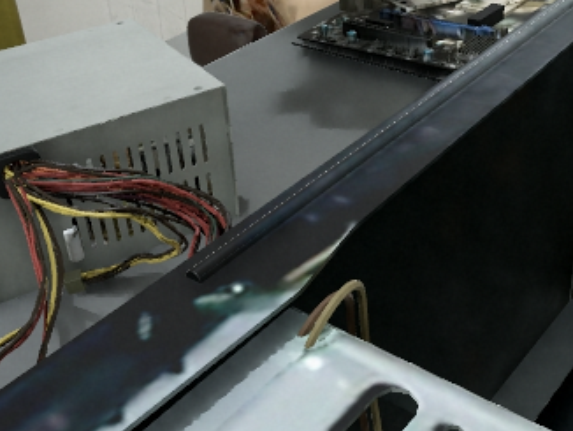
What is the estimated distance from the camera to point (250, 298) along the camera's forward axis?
0.161 m

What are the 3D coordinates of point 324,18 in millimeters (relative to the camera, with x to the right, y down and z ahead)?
(36, -186, 777)

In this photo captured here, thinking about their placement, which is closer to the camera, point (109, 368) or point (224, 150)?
point (109, 368)

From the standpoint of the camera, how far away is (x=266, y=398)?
0.151 metres

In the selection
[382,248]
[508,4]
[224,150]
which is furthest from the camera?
[508,4]

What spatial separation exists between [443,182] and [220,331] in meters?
0.121

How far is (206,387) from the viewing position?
15.5 centimetres

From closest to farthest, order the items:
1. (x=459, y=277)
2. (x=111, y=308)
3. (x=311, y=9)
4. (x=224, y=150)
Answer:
1. (x=459, y=277)
2. (x=111, y=308)
3. (x=224, y=150)
4. (x=311, y=9)

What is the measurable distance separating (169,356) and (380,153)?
0.266 feet

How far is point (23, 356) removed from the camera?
0.412 meters

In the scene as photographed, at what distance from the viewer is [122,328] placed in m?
0.157

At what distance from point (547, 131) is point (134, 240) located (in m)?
0.249

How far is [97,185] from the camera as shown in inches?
15.82

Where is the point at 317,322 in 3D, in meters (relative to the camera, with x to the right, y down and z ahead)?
(0.006, 0.021, 0.163)

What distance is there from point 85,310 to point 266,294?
0.296 metres

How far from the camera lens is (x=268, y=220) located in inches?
7.07

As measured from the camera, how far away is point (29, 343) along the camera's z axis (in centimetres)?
41.9

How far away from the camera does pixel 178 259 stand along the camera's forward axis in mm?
470

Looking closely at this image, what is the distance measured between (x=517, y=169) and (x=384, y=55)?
1.277ft

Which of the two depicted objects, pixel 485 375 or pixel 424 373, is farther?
pixel 485 375

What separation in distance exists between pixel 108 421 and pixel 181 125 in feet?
1.073

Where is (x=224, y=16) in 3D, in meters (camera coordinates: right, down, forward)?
(-0.108, -0.345, 1.427)
